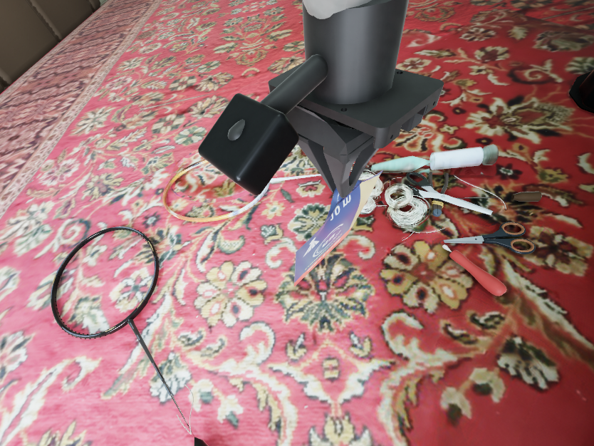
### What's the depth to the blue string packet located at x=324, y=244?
Somewhere near 323 millimetres.

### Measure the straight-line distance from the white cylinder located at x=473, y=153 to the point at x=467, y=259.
206 millimetres

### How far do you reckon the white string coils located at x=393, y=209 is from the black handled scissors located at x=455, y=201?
Roughly 96 millimetres.

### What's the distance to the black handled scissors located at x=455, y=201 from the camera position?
About 428 millimetres.

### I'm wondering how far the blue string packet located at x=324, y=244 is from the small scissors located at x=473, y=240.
243 millimetres or so.

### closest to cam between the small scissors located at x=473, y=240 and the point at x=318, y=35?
Going with the point at x=318, y=35.

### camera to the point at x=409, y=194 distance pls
The camera is 444 millimetres from the point at x=409, y=194.

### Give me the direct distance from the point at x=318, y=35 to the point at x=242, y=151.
About 76 millimetres.

